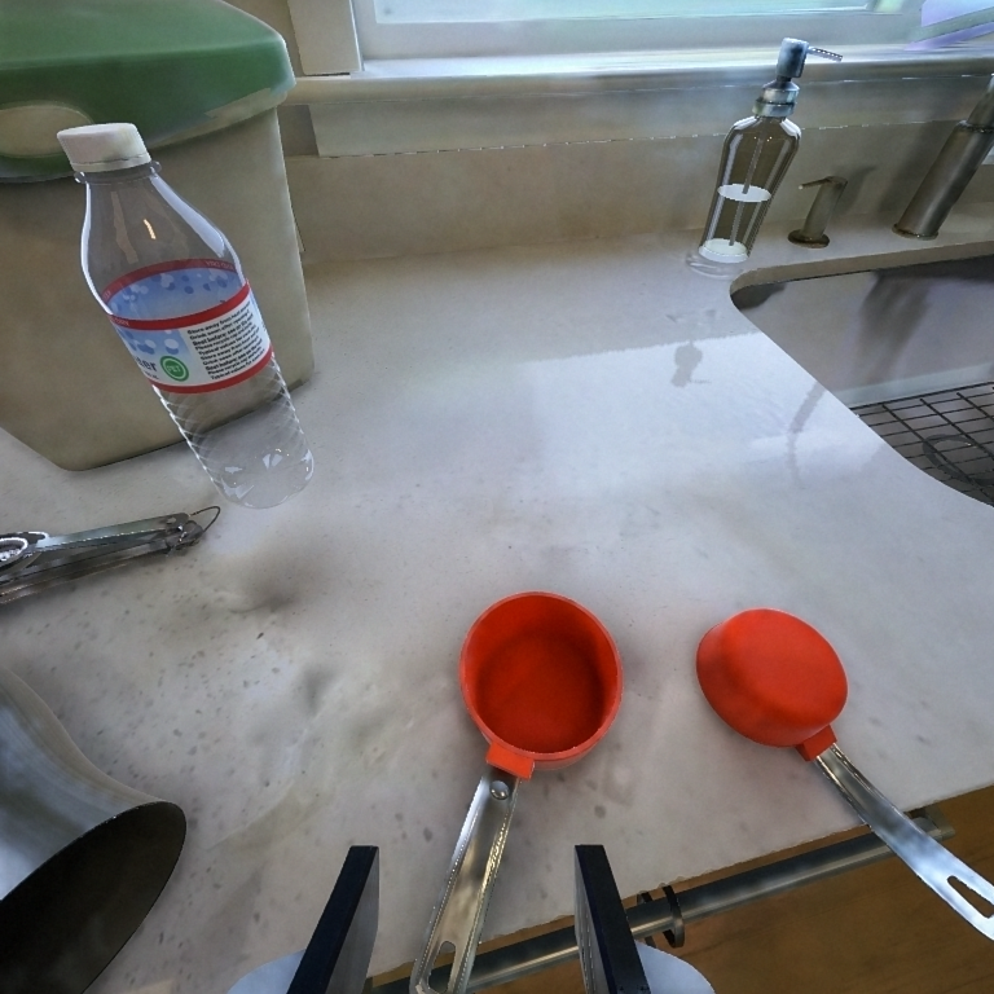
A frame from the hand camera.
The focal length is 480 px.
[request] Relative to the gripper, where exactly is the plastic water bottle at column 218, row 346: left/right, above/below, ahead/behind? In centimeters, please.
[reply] left by 13.0cm, up by 16.7cm, forward by 11.4cm
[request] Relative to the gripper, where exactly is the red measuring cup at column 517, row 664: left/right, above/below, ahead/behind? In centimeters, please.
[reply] right by 1.5cm, up by 0.7cm, forward by 13.1cm
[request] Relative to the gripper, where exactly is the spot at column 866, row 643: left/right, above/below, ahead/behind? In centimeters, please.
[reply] right by 20.6cm, up by 1.4cm, forward by 14.3cm
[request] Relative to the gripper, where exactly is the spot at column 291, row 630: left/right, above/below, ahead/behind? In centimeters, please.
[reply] left by 10.8cm, up by 2.0cm, forward by 14.7cm
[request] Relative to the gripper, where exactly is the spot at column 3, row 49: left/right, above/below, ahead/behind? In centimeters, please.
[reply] left by 21.0cm, up by 28.8cm, forward by 8.9cm
